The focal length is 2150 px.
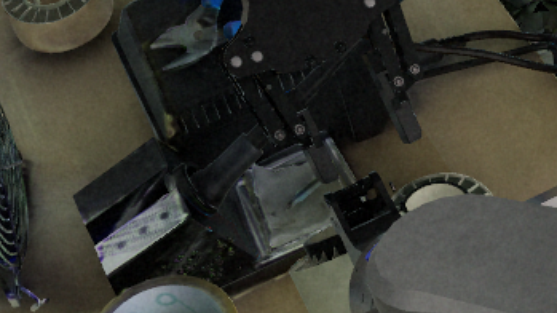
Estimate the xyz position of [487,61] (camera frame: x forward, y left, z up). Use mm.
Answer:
(1310, -128, 58)

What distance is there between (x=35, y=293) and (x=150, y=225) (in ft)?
0.384

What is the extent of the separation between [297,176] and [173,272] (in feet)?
0.340

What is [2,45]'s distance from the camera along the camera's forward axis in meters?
1.424

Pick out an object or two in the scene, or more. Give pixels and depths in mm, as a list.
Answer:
- soldering iron cable [452,50]: 1249 mm
- blue handled cutting pliers [198,31]: 1259 mm
- stator [56,19]: 1376 mm

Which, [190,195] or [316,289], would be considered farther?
[190,195]

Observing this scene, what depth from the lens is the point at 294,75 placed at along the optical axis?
1.251m

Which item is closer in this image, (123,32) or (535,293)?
(535,293)

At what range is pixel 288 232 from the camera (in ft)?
4.090

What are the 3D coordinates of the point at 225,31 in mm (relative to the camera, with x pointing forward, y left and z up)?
(1252, 31, 73)

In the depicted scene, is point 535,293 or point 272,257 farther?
point 272,257

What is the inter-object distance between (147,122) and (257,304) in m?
0.168

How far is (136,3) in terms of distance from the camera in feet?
4.262

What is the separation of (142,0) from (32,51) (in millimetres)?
141

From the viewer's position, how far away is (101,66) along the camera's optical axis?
139.1cm

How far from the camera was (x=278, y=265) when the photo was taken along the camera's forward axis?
1.242 m

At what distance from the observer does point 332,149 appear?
4.184 feet

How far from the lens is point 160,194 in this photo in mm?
1230
